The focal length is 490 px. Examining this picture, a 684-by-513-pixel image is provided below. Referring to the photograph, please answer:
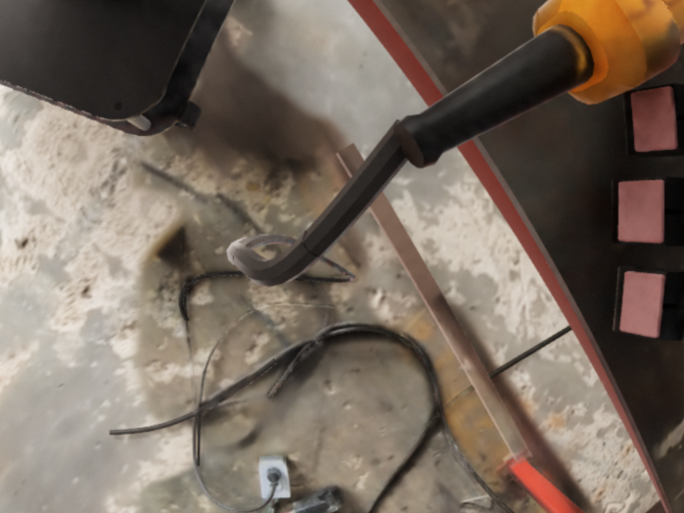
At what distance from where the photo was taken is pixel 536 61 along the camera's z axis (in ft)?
0.405

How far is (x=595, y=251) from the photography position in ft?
0.629

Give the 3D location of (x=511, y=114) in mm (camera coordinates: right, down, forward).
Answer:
(47, -39, 126)

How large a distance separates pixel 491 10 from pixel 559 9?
5.7cm

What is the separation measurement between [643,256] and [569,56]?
0.385 feet

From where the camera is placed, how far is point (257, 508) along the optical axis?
1.065 meters

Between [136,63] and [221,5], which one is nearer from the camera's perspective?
[136,63]

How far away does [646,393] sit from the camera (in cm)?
20.2

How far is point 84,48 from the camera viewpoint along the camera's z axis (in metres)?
0.596

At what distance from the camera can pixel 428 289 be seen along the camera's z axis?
1.068 metres

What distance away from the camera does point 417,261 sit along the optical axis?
105.9cm

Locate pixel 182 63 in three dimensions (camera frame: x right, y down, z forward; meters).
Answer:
(-0.272, -0.325, 0.754)

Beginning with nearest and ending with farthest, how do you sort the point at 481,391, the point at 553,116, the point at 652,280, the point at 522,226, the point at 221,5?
1. the point at 652,280
2. the point at 553,116
3. the point at 522,226
4. the point at 221,5
5. the point at 481,391

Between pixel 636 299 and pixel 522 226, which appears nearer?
pixel 636 299

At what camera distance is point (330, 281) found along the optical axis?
42.16 inches

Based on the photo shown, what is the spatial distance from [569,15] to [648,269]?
0.099 metres

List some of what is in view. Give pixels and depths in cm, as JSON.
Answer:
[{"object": "yellow angle grinder", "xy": [606, 5], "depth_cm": 11.2}, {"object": "transparent electrical connector", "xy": [306, 506], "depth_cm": 108.7}]

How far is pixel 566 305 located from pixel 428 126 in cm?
15.5
